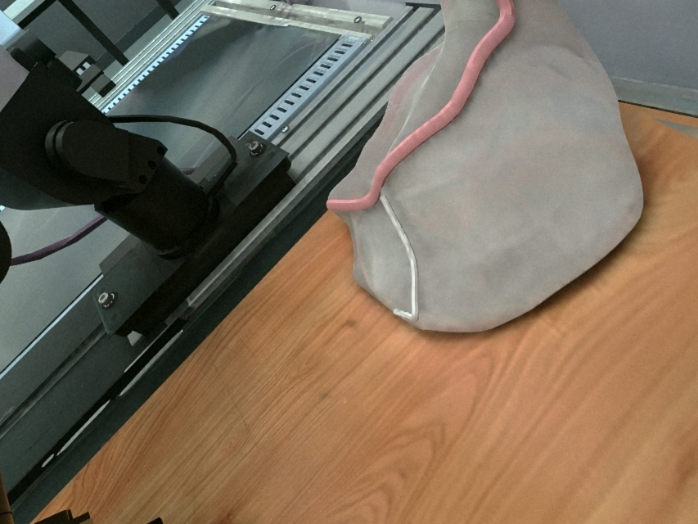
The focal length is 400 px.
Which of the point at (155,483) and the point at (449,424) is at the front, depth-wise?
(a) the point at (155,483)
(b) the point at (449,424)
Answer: (b)
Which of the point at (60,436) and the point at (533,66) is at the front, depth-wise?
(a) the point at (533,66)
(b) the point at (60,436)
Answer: (a)
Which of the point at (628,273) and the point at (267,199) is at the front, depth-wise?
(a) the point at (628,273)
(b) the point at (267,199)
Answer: (a)
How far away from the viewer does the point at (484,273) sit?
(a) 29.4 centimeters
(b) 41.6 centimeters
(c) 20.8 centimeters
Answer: (c)
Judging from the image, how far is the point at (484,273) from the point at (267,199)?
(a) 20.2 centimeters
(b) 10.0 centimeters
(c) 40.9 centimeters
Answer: (a)
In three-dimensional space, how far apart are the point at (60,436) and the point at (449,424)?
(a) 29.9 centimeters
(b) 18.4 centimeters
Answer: (a)
